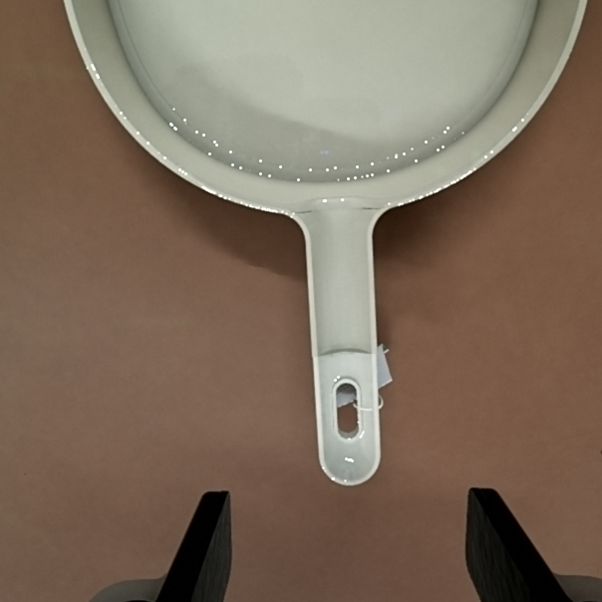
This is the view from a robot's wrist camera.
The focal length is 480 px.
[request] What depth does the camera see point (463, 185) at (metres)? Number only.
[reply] 0.271
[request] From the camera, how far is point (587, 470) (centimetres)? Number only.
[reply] 33.2
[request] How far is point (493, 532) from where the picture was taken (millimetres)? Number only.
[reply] 98
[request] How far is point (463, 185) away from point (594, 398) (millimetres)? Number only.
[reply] 172
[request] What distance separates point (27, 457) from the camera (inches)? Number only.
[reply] 13.5
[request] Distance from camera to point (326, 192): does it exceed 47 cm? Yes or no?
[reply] No
